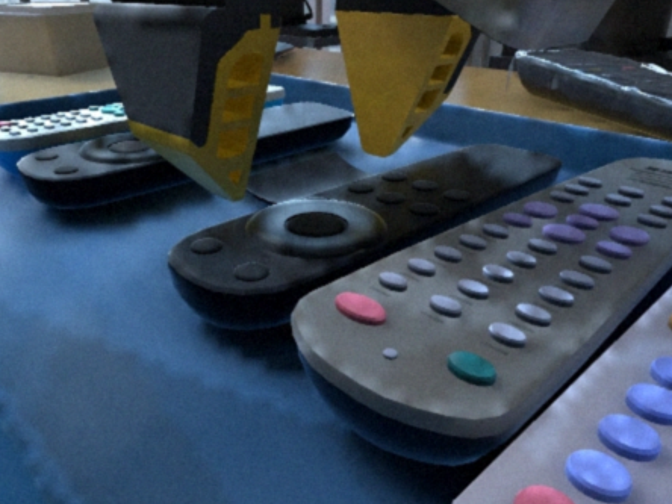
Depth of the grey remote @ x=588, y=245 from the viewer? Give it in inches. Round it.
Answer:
~5 inches
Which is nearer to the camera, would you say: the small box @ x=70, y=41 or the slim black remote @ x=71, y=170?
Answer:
the slim black remote
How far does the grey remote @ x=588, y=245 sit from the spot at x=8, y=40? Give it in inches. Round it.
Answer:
~21 inches
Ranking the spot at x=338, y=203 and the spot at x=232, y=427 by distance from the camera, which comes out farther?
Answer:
the spot at x=338, y=203
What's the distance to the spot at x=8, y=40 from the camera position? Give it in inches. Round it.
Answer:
~19 inches
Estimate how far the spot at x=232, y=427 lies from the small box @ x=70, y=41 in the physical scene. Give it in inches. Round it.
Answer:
~19 inches
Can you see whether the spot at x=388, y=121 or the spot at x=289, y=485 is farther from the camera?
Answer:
the spot at x=388, y=121
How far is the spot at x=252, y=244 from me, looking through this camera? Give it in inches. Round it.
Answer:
~6 inches
